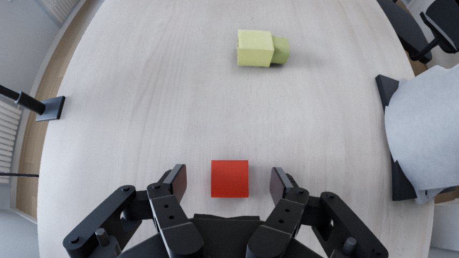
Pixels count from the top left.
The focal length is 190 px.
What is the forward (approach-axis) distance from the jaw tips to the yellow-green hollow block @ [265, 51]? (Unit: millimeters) 63
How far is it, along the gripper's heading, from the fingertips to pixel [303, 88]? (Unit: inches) 3.0
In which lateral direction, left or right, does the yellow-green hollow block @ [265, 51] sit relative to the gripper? right
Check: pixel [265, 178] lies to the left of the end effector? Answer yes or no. no
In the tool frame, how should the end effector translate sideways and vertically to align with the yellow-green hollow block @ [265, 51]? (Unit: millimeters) right by 37, up by 111
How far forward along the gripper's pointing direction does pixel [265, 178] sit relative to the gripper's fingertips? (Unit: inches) 1.1
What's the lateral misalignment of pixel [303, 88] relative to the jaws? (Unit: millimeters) right by 84
